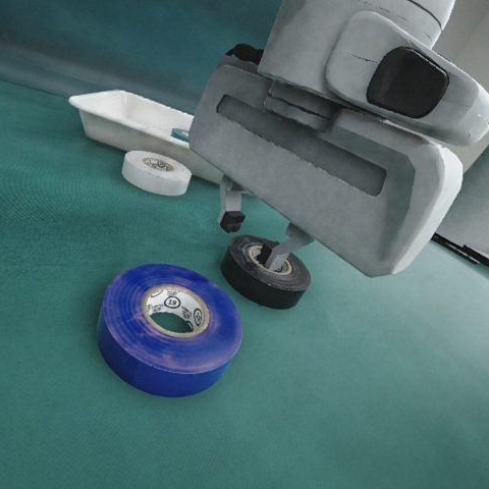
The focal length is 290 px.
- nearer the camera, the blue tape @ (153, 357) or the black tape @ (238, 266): blue tape
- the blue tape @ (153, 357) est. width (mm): 69
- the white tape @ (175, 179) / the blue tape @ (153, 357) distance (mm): 219
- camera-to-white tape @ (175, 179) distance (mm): 312
